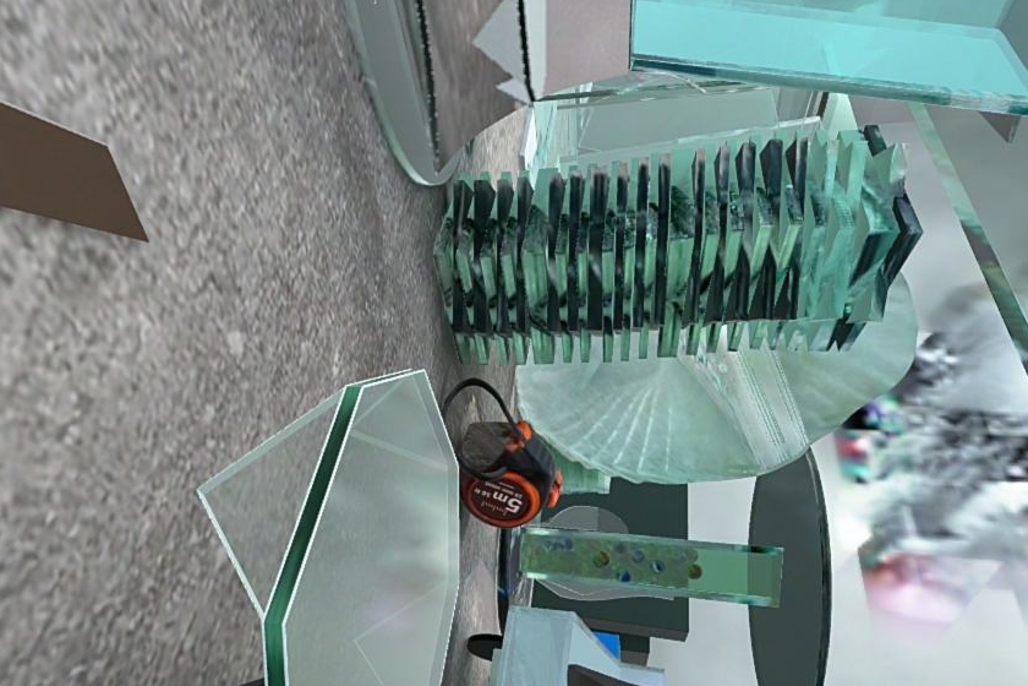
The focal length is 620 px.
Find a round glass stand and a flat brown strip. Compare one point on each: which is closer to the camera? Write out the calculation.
Round glass stand: pixel (799, 586), depth ≈ 52.8 cm
Flat brown strip: pixel (47, 165), depth ≈ 11.6 cm
Comparison: 11.6 < 52.8
Closer: flat brown strip
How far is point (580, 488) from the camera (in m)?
0.840
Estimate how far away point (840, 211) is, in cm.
30.8
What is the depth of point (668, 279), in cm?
34.2
